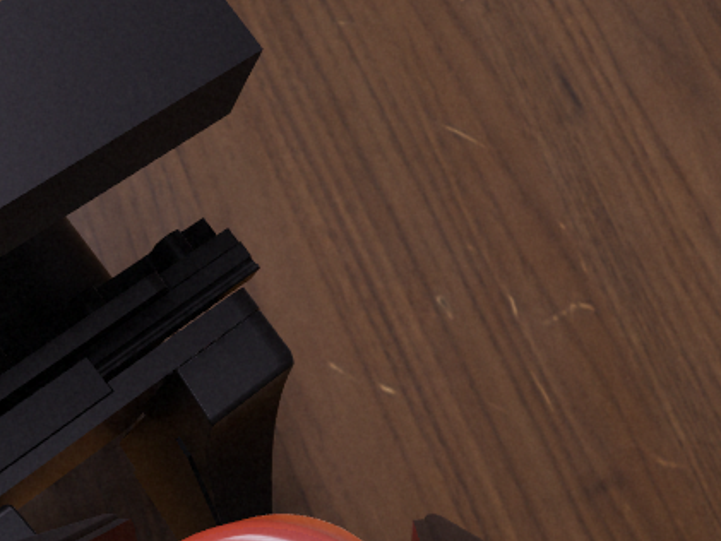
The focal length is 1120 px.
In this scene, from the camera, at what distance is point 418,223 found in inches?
14.95

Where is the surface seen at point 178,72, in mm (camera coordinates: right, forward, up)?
(-26, 162, 29)

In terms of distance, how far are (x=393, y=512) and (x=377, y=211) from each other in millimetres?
101

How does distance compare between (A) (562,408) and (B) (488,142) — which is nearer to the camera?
(A) (562,408)

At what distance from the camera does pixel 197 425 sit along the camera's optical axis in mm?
208

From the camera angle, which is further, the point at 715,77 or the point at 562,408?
the point at 715,77

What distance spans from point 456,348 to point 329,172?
0.074 meters

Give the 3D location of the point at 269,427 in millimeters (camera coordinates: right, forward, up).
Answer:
(-18, 228, -32)

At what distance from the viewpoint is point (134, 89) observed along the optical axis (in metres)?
0.159

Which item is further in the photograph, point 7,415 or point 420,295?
point 420,295

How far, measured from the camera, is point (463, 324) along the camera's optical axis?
0.371 meters

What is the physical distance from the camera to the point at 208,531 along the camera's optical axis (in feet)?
0.286

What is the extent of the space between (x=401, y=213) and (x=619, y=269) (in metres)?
0.079

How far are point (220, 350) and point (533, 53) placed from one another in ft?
0.807

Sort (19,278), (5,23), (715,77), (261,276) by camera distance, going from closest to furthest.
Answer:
(5,23) → (19,278) → (261,276) → (715,77)

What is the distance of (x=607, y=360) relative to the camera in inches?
14.80

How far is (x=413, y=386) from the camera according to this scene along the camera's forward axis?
36.0 cm

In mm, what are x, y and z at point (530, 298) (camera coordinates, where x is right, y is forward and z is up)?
(57, 378, -10)

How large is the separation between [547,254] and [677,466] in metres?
0.083

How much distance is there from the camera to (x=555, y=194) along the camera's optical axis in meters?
0.394

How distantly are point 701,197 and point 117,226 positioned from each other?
0.207 metres

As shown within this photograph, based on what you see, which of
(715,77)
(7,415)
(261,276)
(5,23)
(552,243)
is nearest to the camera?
(5,23)

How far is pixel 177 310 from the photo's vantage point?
0.686 feet
